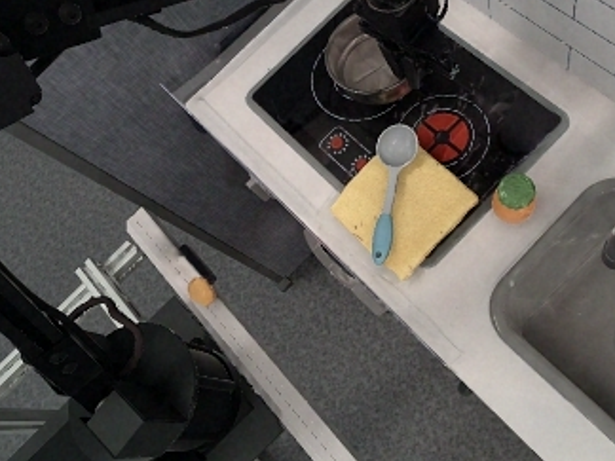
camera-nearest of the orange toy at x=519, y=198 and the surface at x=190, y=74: the orange toy at x=519, y=198
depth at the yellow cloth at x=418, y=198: 50.3 cm
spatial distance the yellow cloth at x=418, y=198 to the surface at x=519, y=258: 10.4 cm
